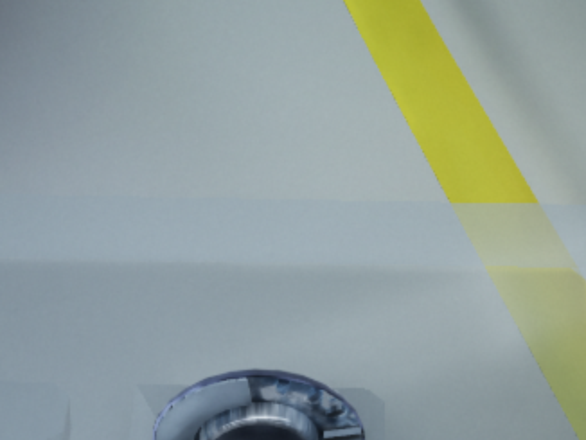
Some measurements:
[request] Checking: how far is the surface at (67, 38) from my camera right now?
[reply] Somewhere near 22.1 cm.
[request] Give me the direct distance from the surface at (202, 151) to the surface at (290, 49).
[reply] ~3.3 cm
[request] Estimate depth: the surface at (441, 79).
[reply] It's 21.2 cm away.
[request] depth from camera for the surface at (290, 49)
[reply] It's about 21.8 cm away.
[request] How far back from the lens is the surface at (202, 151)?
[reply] It's 20.2 cm away.
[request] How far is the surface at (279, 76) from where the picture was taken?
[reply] I'd estimate 21.3 cm.
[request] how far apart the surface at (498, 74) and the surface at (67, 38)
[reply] ~9.5 cm
